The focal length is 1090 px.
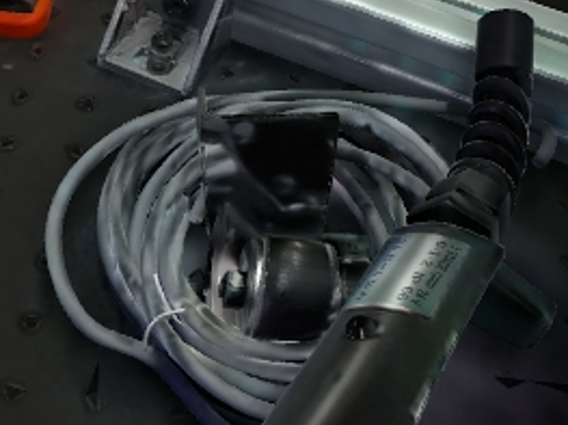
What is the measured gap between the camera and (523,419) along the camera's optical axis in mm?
342

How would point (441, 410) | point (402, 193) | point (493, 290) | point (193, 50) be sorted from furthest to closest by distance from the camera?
point (193, 50) > point (402, 193) > point (441, 410) > point (493, 290)

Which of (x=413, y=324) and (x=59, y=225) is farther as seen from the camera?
(x=59, y=225)

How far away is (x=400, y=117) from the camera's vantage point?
0.423 m

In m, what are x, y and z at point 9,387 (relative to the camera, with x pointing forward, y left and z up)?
(0.331, 0.084, -0.054)

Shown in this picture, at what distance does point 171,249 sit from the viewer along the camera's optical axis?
341mm

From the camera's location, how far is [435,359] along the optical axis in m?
0.267

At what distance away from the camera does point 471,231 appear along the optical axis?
0.316m

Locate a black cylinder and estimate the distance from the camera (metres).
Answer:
(325,419), 0.245 metres

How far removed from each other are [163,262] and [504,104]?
4.82 inches

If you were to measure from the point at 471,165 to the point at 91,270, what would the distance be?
0.422 feet

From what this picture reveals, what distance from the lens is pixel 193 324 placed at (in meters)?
0.320

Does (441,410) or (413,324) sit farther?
(441,410)

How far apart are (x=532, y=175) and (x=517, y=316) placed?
10.9 centimetres

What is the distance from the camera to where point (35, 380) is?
0.332 meters

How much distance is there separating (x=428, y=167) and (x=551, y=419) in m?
0.091

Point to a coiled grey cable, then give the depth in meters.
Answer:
(137, 259), 0.342 meters

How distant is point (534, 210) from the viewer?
0.399 meters

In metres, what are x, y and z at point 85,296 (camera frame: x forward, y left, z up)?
(0.354, 0.065, -0.028)
